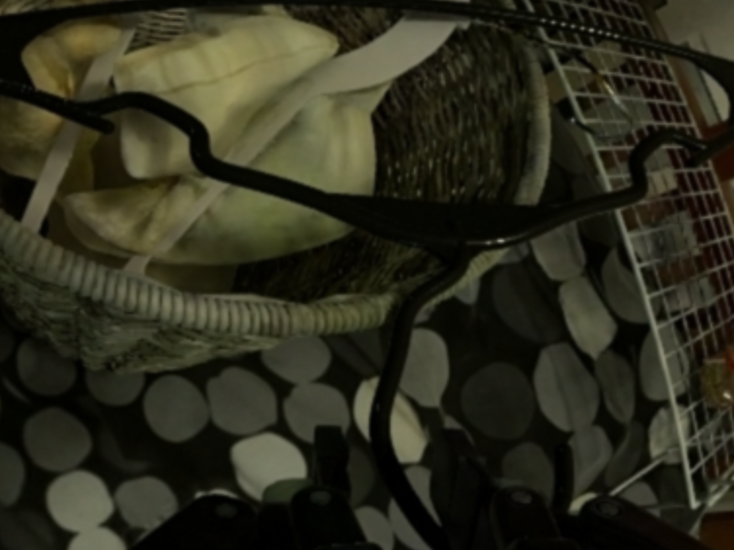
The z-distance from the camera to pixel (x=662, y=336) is 29 inches.
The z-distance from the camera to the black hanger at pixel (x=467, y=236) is 8 inches.
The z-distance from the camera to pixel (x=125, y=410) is 15 inches.
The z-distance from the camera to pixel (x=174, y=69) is 9 inches.
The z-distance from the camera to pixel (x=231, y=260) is 12 inches.
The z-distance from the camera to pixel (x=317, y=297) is 13 inches.
